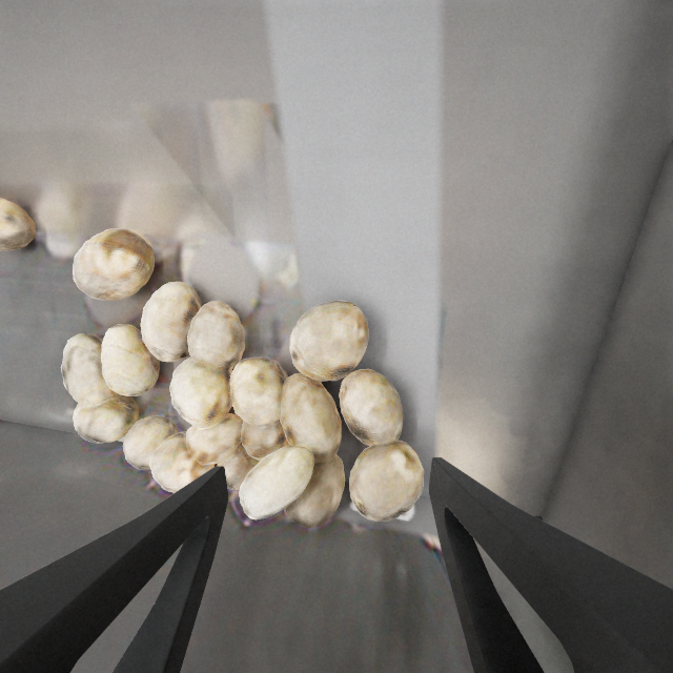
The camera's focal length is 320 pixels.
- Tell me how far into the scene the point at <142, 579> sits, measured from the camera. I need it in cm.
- 6.3 centimeters
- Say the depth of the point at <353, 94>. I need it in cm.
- 17.4 centimeters
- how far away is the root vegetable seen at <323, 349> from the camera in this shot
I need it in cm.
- 18.6 centimeters
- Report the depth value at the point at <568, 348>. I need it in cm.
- 19.6 centimeters
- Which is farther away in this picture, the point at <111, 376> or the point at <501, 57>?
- The point at <111, 376>
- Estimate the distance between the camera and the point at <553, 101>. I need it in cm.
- 15.8 centimeters
